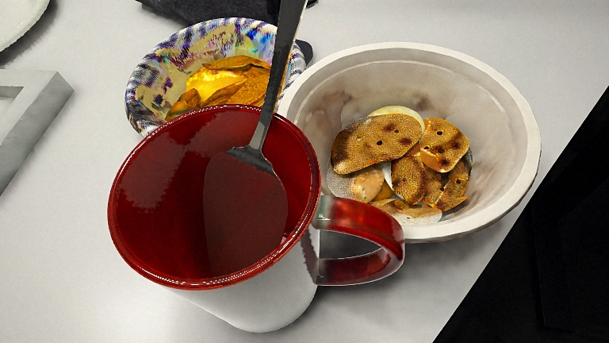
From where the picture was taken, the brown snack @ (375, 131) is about 275 mm away.
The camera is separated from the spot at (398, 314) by 221 mm.
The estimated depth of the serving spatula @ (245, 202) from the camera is 182 mm.
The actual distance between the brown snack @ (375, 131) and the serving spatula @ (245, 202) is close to 131 mm.
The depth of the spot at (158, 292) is 242 mm.
